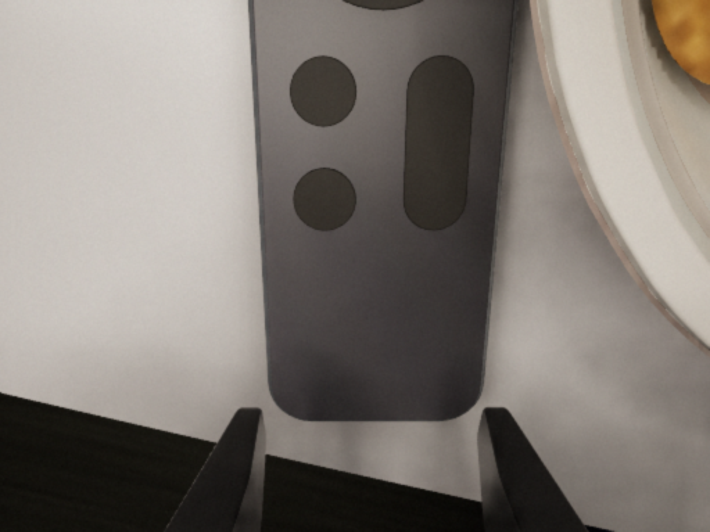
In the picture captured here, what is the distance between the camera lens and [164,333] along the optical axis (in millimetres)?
150

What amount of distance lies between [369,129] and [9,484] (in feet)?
3.99

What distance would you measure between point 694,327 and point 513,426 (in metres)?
0.04

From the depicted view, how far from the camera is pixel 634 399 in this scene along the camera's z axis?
15.5cm

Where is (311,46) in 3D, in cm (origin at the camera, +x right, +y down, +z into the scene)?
(-0.8, -3.8, 11.8)

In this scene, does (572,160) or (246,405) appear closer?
(572,160)

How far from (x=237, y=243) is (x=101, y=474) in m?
1.10

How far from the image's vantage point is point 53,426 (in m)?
1.08

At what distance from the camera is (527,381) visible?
15.4 cm

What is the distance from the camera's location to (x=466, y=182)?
12.6 centimetres

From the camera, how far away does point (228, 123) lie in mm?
132

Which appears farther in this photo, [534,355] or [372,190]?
[534,355]

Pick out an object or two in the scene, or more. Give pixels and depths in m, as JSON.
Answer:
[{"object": "dark grey remote", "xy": [397, 230], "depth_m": 0.131}]

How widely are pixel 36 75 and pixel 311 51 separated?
0.05m

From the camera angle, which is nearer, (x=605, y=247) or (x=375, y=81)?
(x=375, y=81)

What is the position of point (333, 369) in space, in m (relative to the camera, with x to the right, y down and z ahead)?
(-0.005, 0.022, 0.143)

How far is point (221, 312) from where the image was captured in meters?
0.15

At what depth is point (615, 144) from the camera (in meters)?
0.07
